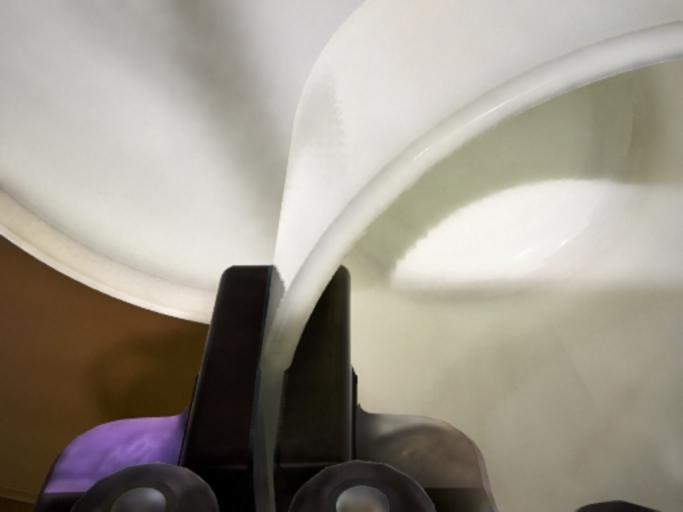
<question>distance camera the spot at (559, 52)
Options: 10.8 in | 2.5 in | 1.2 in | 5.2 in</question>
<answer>2.5 in</answer>
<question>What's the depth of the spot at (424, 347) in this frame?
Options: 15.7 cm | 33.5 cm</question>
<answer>15.7 cm</answer>
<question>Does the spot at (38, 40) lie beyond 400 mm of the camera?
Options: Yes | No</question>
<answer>No</answer>
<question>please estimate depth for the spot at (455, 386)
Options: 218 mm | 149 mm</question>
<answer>149 mm</answer>
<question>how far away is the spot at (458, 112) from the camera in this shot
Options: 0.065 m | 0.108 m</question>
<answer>0.065 m</answer>
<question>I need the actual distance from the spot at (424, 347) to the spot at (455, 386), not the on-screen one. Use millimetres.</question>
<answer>12 mm</answer>
